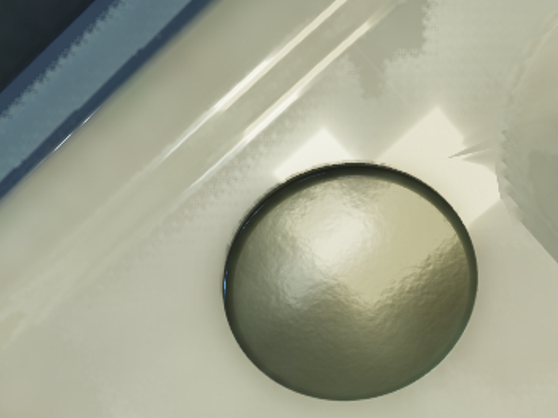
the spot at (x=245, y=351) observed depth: 25.3 centimetres
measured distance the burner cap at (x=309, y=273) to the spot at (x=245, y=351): 2.8 centimetres
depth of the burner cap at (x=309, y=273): 24.5 centimetres
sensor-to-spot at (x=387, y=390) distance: 25.9 centimetres
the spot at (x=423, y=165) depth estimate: 24.2 centimetres
